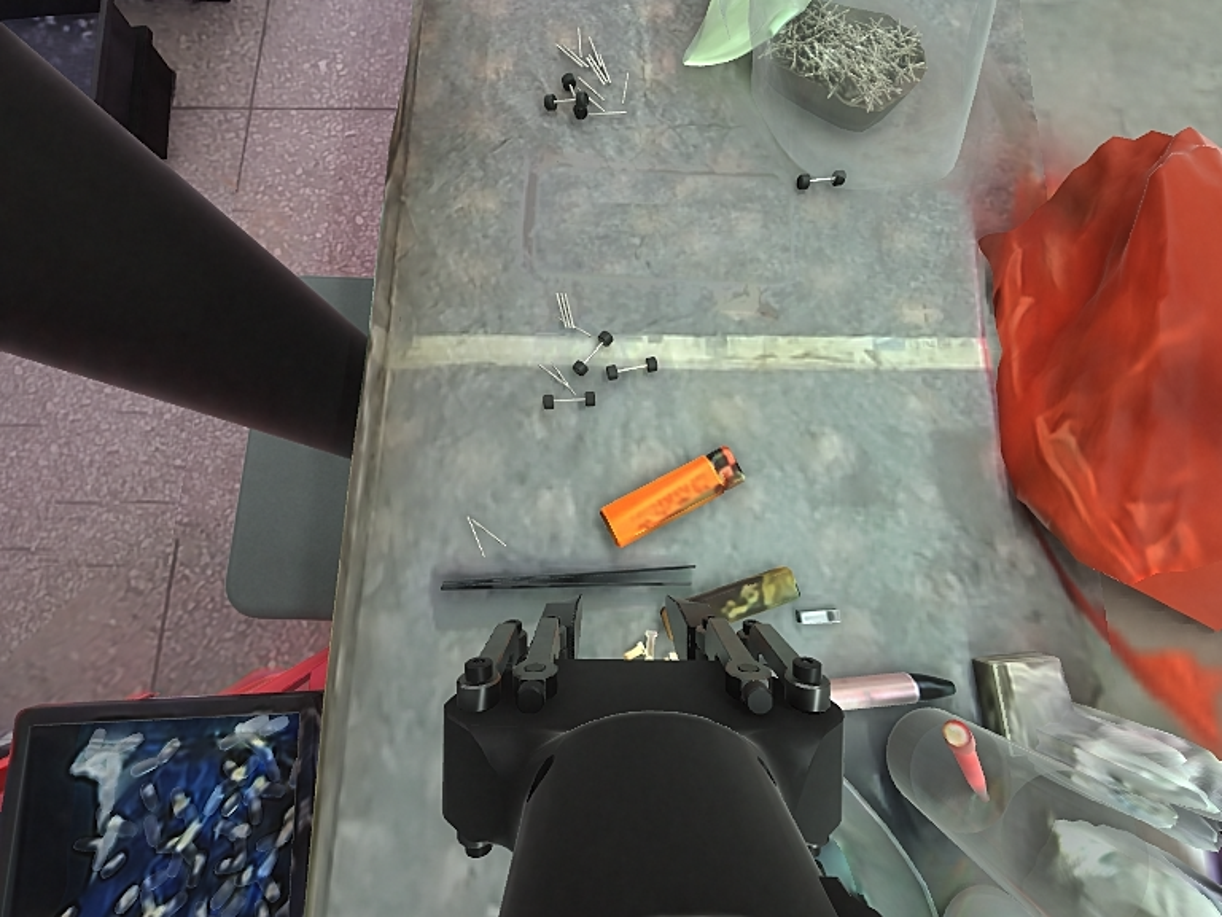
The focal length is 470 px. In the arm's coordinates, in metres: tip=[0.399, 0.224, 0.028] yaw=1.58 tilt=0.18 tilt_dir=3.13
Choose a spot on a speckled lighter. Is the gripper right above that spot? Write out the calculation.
Speckled lighter: at (754, 602)
Going straight down, the gripper lands at: (620, 592)
Offset right in the picture ≈ 0.071 m
Offset up in the picture ≈ -0.005 m
Picture right, in the arm's axes = (cos(yaw), sin(yaw)) = (cos(1.58), sin(1.58)) = (-0.009, 1.000)
Picture up, in the arm's axes = (-sin(yaw), cos(yaw)) = (-1.000, -0.009)
Move = offset right × picture right + offset up × picture up = 0.071 × (-0.009, 1.000) + (-0.005) × (-1.000, -0.009) = (0.004, 0.071) m
Goal = tip + move = (0.399, 0.224) + (0.004, 0.071) = (0.403, 0.295) m
Length of the move = √(0.004² + 0.071²) = 0.071 m
Lined up (within 0.02 m)? 0.071 ≥ 0.02, so no
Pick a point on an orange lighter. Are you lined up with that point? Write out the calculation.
Orange lighter: at (667, 507)
Going straight down, the gripper lands at: (620, 592)
Offset right in the picture ≈ 0.024 m
Offset up in the picture ≈ 0.047 m
Picture right, in the arm's axes = (cos(yaw), sin(yaw)) = (cos(1.58), sin(1.58)) = (-0.009, 1.000)
Picture up, in the arm's axes = (-sin(yaw), cos(yaw)) = (-1.000, -0.009)
Move = offset right × picture right + offset up × picture up = 0.024 × (-0.009, 1.000) + 0.047 × (-1.000, -0.009) = (-0.047, 0.024) m
Goal = tip + move = (0.399, 0.224) + (-0.047, 0.024) = (0.352, 0.248) m
Length of the move = √((-0.047)² + 0.024²) = 0.053 m
Lined up (within 0.02 m)? 0.053 ≥ 0.02, so no
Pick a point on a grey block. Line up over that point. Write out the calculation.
Grey block: at (1007, 714)
Going straight down, the gripper lands at: (620, 592)
Offset right in the picture ≈ 0.196 m
Offset up in the picture ≈ -0.058 m
Picture right, in the arm's axes = (cos(yaw), sin(yaw)) = (cos(1.58), sin(1.58)) = (-0.009, 1.000)
Picture up, in the arm's axes = (-sin(yaw), cos(yaw)) = (-1.000, -0.009)
Move = offset right × picture right + offset up × picture up = 0.196 × (-0.009, 1.000) + (-0.058) × (-1.000, -0.009) = (0.056, 0.197) m
Goal = tip + move = (0.399, 0.224) + (0.056, 0.197) = (0.455, 0.421) m
Length of the move = √(0.056² + 0.197²) = 0.205 m
Lined up before moving (within 0.02 m)? 0.205 ≥ 0.02, so no
